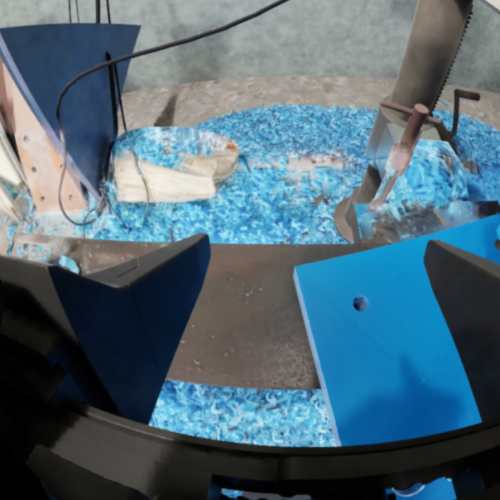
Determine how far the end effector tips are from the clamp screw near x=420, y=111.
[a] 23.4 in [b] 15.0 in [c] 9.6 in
[c]

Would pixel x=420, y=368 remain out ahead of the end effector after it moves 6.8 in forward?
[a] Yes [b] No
[b]

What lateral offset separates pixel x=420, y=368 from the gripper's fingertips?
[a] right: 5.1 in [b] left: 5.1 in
[a]

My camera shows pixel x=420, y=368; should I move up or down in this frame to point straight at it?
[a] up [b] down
[b]

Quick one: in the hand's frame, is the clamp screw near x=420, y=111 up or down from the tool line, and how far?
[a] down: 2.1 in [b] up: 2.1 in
[b]

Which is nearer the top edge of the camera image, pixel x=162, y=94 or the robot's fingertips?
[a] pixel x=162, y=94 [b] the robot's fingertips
[a]

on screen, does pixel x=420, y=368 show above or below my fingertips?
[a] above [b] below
[b]

